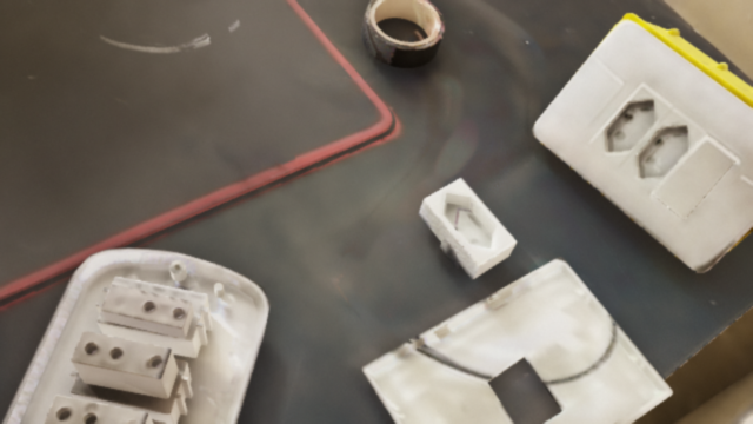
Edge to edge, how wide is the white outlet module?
0.031 m
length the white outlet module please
0.045 m
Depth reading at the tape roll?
0.445 m
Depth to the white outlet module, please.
0.389 m
